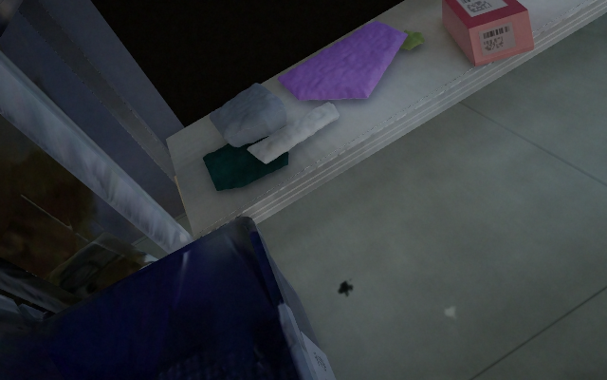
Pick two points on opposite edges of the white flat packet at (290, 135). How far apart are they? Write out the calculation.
Real size ≈ 19.7 cm
Edge pixels: (255, 156), (336, 109)
Apparent size = √((336 − 255)² + (156 − 109)²) = 94 px
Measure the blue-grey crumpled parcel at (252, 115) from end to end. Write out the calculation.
Real size ≈ 14.4 cm
Edge pixels: (222, 136), (279, 97)
Apparent size = √((279 − 222)² + (136 − 97)²) = 69 px
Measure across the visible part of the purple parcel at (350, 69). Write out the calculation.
Real size ≈ 29.2 cm
Edge pixels: (301, 100), (407, 36)
Apparent size = √((407 − 301)² + (100 − 36)²) = 124 px
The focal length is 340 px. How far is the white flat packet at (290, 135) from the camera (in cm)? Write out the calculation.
Depth = focal length × real size ÷ apparent size = 340 × 19.7 ÷ 94 = 71.3 cm
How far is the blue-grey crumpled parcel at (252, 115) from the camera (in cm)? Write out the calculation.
Depth = focal length × real size ÷ apparent size = 340 × 14.4 ÷ 69 = 71.0 cm
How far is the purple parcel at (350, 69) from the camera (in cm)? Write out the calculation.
Depth = focal length × real size ÷ apparent size = 340 × 29.2 ÷ 124 = 80.1 cm
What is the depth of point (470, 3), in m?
0.734
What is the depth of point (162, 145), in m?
0.901
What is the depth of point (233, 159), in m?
0.738
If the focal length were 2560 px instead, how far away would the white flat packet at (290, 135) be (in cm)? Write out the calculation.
Depth = focal length × real size ÷ apparent size = 2560 × 19.7 ÷ 94 = 536.5 cm
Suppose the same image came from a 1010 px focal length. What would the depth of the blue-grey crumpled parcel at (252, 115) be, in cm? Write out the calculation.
Depth = focal length × real size ÷ apparent size = 1010 × 14.4 ÷ 69 = 210.8 cm
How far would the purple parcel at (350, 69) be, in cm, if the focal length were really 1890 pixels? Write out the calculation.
Depth = focal length × real size ÷ apparent size = 1890 × 29.2 ÷ 124 = 445.1 cm
